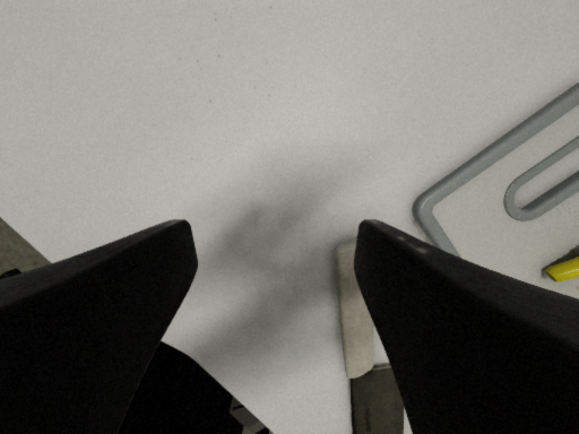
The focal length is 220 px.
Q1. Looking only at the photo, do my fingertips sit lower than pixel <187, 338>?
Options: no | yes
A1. no

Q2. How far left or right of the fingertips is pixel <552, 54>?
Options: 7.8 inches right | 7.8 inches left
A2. 7.8 inches right

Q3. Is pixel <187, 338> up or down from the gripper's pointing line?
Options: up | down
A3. down

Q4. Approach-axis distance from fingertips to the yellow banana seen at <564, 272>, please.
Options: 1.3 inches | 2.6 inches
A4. 2.6 inches

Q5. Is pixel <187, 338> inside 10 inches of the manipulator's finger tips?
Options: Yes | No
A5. Yes

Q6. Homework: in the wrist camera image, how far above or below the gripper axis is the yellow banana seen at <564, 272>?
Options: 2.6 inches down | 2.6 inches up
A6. 2.6 inches down

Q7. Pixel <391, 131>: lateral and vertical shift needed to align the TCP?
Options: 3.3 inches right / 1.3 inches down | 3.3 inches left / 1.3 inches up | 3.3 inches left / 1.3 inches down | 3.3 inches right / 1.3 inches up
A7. 3.3 inches right / 1.3 inches up

